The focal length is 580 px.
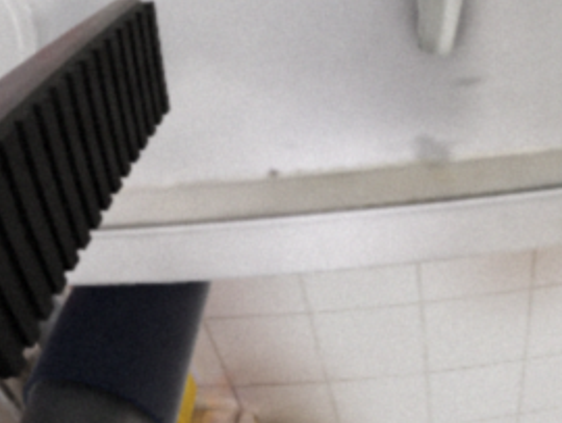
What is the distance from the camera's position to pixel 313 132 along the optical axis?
282 millimetres

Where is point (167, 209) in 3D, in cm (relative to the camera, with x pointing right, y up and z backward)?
(-6.1, 0.0, -30.8)

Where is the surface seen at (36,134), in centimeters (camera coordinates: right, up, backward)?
(-2.7, 0.8, -6.0)

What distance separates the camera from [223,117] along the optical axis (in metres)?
0.28

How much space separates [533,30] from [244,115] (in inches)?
5.66

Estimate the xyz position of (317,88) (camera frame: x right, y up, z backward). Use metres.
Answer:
(0.017, 0.057, -0.268)

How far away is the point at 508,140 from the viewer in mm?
272

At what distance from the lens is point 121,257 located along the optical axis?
0.33 m

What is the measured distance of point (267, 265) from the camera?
12.45 inches

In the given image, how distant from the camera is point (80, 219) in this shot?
71mm

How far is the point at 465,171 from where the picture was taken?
0.915 feet

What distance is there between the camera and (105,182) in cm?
7.8

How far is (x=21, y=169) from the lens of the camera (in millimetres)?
57
